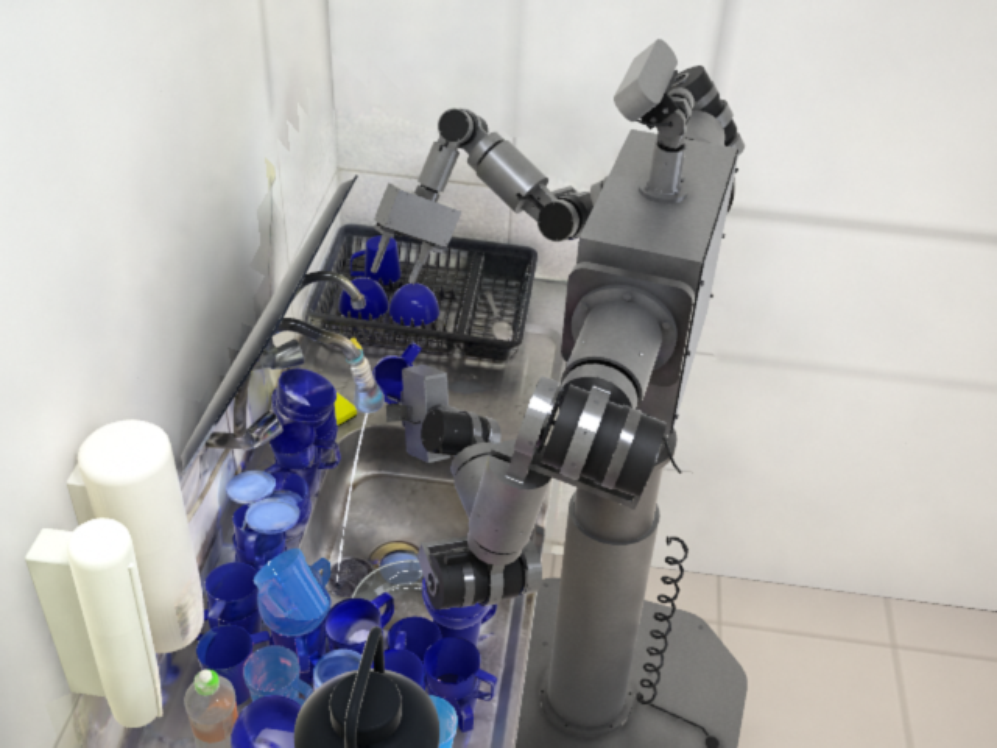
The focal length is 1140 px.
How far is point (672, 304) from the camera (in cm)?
144.1
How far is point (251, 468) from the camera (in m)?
2.032
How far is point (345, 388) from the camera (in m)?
2.253
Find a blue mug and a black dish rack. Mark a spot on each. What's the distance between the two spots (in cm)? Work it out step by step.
Blue mug: at (299, 448), depth ≈ 202.3 cm
Black dish rack: at (517, 257), depth ≈ 248.5 cm
Gap across the image ≈ 55.2 cm
Depth gap = 248.5 - 202.3 = 46.2 cm
Total distance = sqrt(gap across the image^2 + depth gap^2) = sqrt(55.2^2 + 46.2^2) = 72.0 cm
